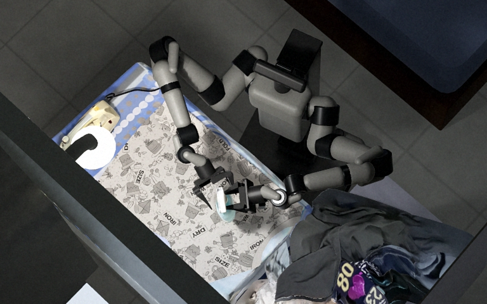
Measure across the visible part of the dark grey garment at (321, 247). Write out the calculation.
Physical size ≈ 47.1 cm
Endpoints: (276, 287), (376, 200)
Size in pixels = sqrt((376 - 276)^2 + (287 - 200)^2) = 133 px
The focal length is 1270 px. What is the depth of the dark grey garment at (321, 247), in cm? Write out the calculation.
Depth = focal length * physical size / size in pixels = 1270 * 47.1 / 133 = 449.8 cm
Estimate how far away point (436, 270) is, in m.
4.250
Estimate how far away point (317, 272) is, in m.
4.212
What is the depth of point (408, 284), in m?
4.113
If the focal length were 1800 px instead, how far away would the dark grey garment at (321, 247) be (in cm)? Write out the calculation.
Depth = focal length * physical size / size in pixels = 1800 * 47.1 / 133 = 637.4 cm
